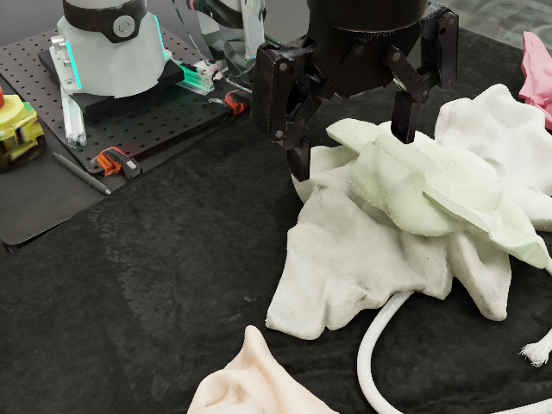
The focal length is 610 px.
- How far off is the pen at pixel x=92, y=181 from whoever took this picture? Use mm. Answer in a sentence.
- I'd estimate 870mm.
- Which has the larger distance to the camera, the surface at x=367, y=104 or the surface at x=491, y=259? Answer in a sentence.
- That's the surface at x=367, y=104.
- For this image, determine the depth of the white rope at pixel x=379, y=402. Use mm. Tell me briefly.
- 525mm or so.
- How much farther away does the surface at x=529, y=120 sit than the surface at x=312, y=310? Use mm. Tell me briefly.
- Looks like 144mm.
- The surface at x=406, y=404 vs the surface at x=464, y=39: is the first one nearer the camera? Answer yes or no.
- yes
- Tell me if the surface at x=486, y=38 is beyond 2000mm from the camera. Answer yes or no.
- no
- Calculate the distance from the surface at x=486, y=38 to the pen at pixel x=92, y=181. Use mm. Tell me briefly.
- Roughly 661mm.
